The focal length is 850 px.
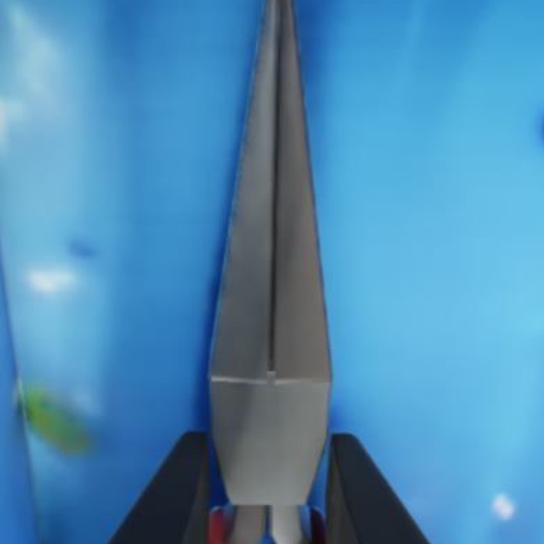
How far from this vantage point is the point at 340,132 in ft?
0.368

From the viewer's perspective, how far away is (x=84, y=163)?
0.114 meters

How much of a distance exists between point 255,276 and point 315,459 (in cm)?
2.7

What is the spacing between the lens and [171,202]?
117 millimetres

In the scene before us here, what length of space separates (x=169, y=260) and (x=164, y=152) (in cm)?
1.6

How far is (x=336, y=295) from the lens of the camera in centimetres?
12.3

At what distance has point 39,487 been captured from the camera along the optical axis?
13.9 cm

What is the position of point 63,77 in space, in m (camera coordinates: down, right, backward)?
(-0.025, -0.027, -0.109)

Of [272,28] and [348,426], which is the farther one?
[348,426]

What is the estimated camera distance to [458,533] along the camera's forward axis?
0.143 meters

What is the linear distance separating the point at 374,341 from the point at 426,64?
0.041 metres

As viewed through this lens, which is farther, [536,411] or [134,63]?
[536,411]

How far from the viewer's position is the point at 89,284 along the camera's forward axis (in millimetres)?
122

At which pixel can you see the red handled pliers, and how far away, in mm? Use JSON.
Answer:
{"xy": [267, 454], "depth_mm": 106}

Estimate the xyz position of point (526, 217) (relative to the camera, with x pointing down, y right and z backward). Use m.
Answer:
(-0.008, 0.035, -0.117)

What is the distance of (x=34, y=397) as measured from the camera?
0.430 feet

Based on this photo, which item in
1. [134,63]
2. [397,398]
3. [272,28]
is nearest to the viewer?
[272,28]

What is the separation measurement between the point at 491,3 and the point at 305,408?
2.15 inches
